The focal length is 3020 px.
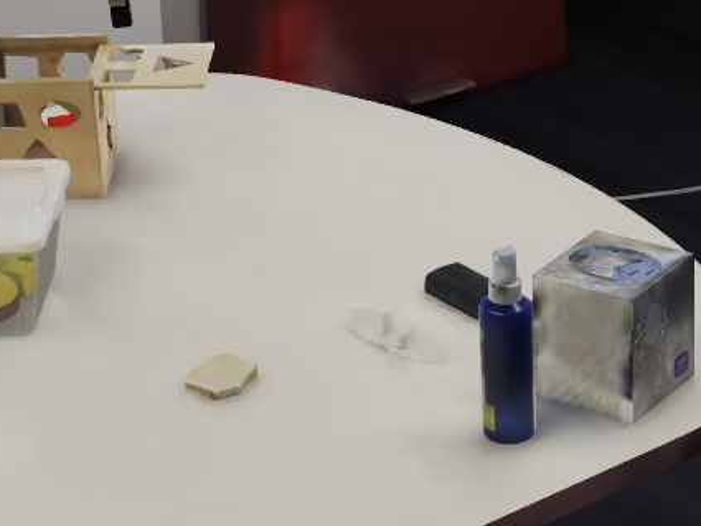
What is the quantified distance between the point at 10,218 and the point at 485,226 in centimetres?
52.6

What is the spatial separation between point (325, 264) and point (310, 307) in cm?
10.0

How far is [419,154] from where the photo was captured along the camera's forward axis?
3.42 m

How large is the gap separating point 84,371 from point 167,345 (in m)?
0.09

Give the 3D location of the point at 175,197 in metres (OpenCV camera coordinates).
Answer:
(-0.194, -0.073, 3.349)

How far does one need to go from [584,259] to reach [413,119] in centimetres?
67.8

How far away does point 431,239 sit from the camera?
10.554ft

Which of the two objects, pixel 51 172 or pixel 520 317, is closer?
pixel 520 317

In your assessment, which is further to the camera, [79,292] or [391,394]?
[79,292]

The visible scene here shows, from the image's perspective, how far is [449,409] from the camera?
9.441 ft

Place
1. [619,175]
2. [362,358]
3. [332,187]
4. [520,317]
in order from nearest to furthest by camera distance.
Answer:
[520,317]
[362,358]
[332,187]
[619,175]

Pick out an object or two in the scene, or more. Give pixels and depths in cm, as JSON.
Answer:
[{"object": "tissue box", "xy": [629, 304], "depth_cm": 278.1}, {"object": "blue spray bottle", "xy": [497, 337], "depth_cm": 276.1}]

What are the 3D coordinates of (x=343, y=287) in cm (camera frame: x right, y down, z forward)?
(-0.7, 2.6, 312.4)

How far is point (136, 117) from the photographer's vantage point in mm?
3557

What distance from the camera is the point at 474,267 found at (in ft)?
10.34

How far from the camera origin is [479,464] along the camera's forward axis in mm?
2781

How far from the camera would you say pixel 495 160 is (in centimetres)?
339.4

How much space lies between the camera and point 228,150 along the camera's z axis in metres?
3.46
